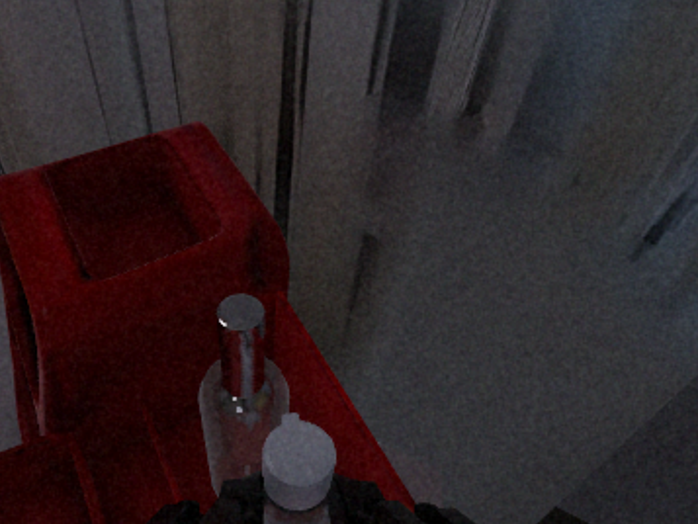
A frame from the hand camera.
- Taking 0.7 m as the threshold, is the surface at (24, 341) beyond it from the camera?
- no
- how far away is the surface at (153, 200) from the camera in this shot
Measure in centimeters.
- 35.7 cm
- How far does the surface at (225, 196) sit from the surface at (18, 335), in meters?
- 0.148 m
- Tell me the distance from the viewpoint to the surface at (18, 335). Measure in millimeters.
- 319 mm
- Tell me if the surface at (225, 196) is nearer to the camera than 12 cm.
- no
